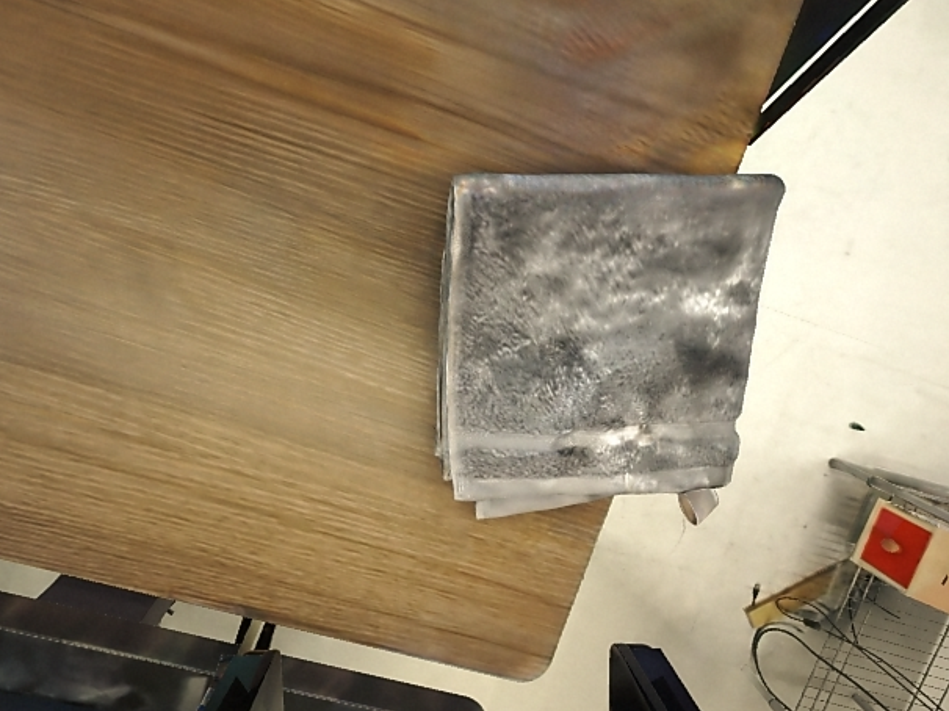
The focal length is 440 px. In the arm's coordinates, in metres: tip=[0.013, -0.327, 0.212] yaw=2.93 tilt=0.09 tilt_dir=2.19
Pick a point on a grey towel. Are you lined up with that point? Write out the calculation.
Grey towel: pixel (542, 328)
Where the gripper would land: (422, 395)
Offset right in the picture ≈ 0.058 m
Offset up in the picture ≈ 0.041 m
Picture right, in the arm's axes = (cos(yaw), sin(yaw)) = (cos(2.93), sin(2.93)) = (-0.978, 0.210)
Picture up, in the arm's axes = (-sin(yaw), cos(yaw)) = (-0.210, -0.978)
Move = offset right × picture right + offset up × picture up = 0.058 × (-0.978, 0.210) + 0.041 × (-0.210, -0.978) = (-0.065, -0.028) m
New position = tip + move = (0.013, -0.327) + (-0.065, -0.028) = (-0.052, -0.355) m
Distance to move = √((-0.065)² + (-0.028)²) = 0.071 m
Lined up (within 0.02 m)? 0.071 ≥ 0.02, so no
